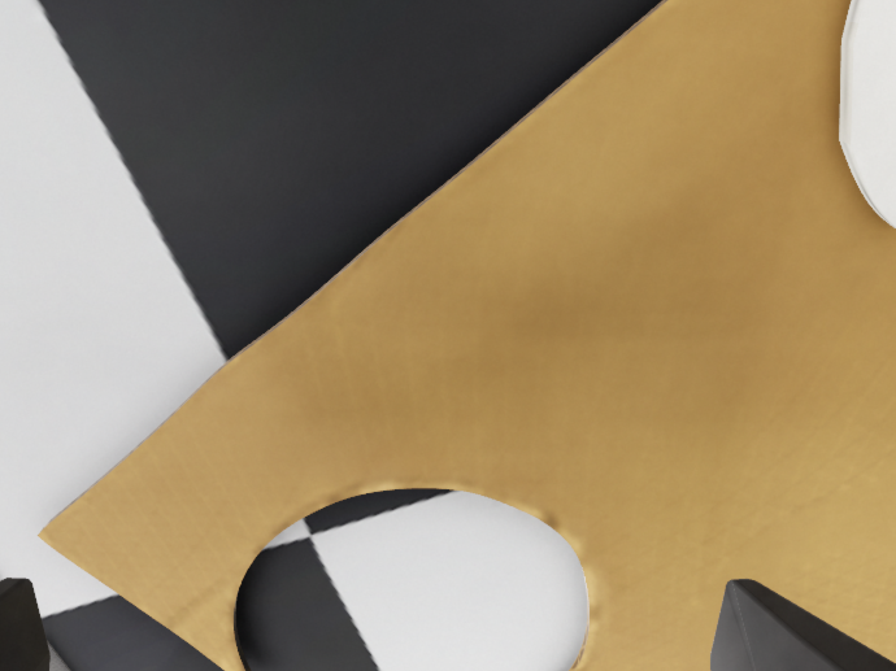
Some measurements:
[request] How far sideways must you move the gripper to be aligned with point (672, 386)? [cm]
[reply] right 5.1
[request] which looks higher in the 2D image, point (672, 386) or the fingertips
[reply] point (672, 386)
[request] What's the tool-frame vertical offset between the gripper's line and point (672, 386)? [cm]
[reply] up 0.3
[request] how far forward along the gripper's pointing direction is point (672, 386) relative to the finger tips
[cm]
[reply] 5.5
